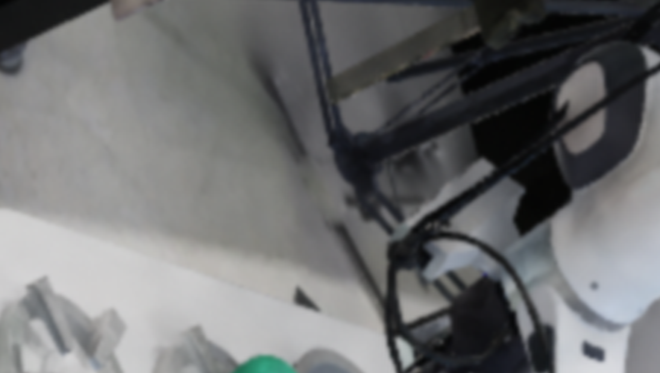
How far off is the spot at (x=198, y=327) from whoever took this picture?

about 2.65 m

In this photo, does the spot at (x=332, y=339) lie less than 1.2 m from the point the shot was taken from? Yes or no?

no

What is the true 3D distance from the spot at (x=198, y=327) to the spot at (x=514, y=289)?

about 0.21 m

